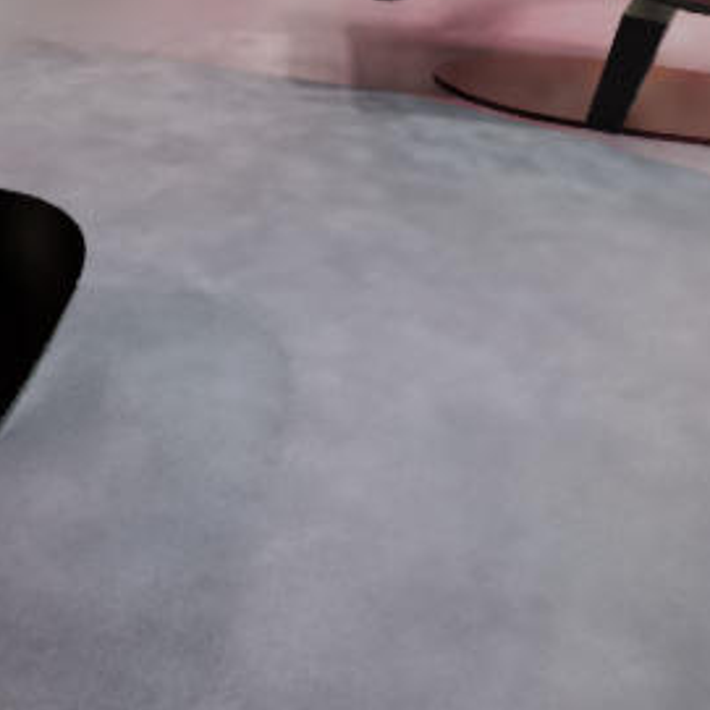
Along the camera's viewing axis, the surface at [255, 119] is 3.04 metres out.
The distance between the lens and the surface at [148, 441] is 1.99 metres.
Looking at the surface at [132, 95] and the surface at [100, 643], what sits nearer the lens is the surface at [100, 643].
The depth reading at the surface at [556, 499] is 2.04 metres.
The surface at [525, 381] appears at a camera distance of 2.29 metres.
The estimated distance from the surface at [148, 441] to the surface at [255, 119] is 1.22 metres.
